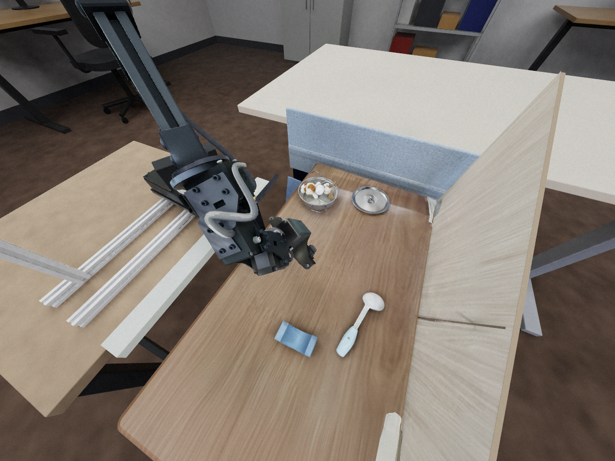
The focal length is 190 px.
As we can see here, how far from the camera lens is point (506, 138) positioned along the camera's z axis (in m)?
0.30

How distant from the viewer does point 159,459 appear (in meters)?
0.25

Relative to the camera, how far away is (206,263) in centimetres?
113.5

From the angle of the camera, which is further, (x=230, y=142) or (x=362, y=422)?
(x=230, y=142)

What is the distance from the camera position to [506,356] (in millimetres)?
166

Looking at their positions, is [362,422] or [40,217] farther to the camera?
[40,217]

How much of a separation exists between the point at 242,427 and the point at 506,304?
358mm

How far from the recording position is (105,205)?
501 millimetres

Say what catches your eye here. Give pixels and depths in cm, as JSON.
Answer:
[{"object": "blue block", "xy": [286, 335], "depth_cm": 31.3}, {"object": "silver pot lid", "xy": [367, 197], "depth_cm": 50.6}, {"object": "white toy", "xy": [313, 191], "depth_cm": 49.5}]

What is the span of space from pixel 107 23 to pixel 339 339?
43.3cm

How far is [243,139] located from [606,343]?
8.810 ft

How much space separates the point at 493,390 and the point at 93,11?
42.4cm

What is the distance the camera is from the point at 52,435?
0.74 metres

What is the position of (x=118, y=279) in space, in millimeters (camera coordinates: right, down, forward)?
(-368, 93, 370)

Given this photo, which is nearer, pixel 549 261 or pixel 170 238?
pixel 170 238

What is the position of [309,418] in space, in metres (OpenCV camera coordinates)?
(0.003, 0.267, 0.274)

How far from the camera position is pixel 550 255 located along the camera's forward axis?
94.9cm

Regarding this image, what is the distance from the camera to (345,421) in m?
0.27
